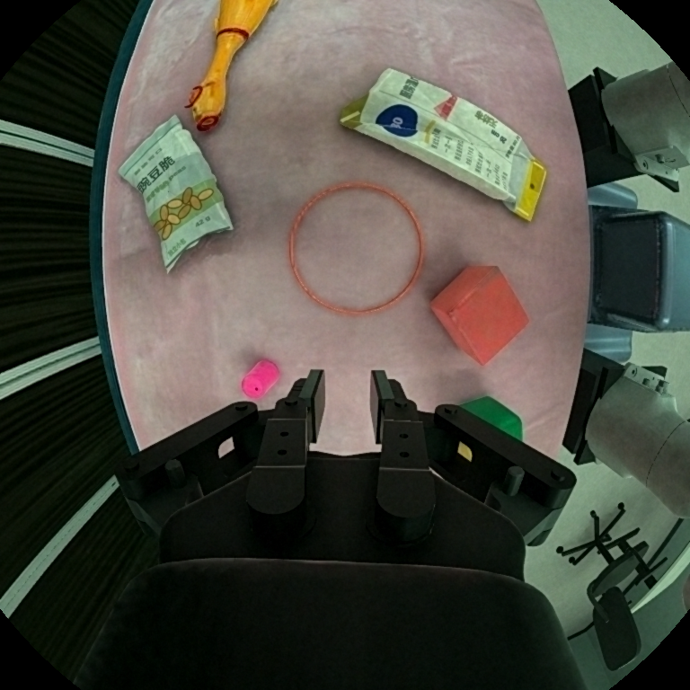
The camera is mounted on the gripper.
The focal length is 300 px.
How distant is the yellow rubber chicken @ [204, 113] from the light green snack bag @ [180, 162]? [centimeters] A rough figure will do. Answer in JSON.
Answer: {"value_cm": 6}
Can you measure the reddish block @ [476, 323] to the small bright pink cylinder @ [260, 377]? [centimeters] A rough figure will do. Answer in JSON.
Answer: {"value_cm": 22}
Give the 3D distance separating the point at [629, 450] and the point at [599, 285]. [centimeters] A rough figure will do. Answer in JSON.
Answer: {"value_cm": 34}
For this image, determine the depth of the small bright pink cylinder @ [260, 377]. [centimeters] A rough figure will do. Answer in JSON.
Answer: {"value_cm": 30}
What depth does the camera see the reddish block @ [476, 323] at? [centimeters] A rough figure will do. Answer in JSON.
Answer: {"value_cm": 25}
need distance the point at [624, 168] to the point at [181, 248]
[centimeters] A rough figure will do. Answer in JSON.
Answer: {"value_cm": 70}
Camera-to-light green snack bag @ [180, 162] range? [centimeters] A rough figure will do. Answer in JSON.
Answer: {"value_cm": 26}
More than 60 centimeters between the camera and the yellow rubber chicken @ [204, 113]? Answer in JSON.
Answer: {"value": false}
